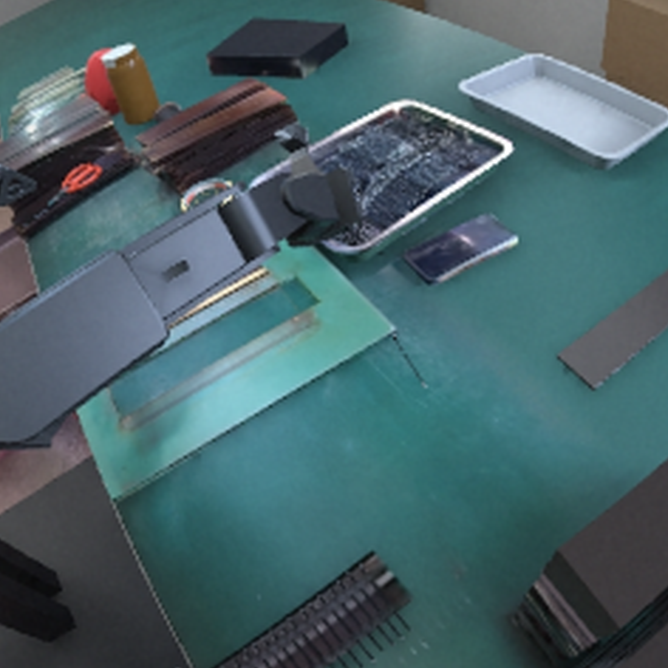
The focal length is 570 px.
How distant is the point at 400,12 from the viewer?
56.78 inches

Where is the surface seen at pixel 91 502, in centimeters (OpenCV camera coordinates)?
(-55.9, 37.8, 118.7)

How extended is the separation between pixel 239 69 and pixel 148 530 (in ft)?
3.588

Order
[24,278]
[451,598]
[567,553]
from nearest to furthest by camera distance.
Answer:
[567,553] < [451,598] < [24,278]

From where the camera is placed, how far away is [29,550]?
112.5 cm

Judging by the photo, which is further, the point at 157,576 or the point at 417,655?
the point at 157,576

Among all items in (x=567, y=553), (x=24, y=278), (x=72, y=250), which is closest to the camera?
(x=567, y=553)

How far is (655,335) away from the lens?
2.093 ft

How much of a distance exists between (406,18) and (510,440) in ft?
4.210

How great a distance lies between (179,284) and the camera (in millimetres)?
466

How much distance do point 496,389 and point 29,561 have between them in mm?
975

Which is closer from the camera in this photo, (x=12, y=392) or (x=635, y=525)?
(x=635, y=525)

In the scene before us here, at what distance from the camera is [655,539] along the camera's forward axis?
0.293m

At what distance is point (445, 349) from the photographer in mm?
678

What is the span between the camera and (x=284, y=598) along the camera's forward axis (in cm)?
51.5

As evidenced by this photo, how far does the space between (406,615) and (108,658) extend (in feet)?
2.609

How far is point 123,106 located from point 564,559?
1.240 metres

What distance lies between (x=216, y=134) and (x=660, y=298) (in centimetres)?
76.0

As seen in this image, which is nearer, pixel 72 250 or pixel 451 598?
pixel 451 598

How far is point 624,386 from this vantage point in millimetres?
607

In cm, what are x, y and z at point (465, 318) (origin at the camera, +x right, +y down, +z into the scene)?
(16.5, -2.1, 70.4)

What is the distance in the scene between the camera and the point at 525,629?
44.4 cm

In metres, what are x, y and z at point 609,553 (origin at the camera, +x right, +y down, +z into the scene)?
(0.165, 0.129, 0.294)
